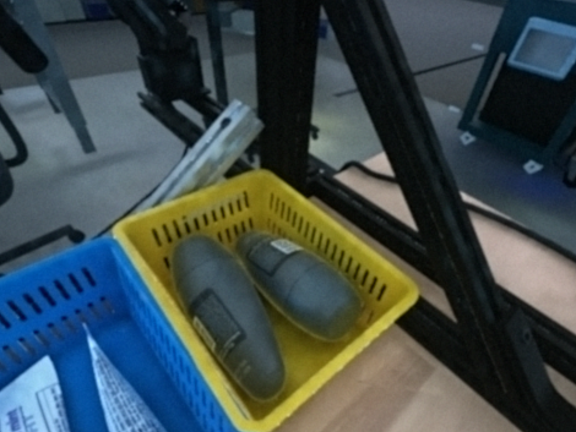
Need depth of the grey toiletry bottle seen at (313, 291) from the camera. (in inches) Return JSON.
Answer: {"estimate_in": 7.4}
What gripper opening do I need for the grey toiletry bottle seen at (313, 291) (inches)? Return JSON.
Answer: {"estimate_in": 1.7}
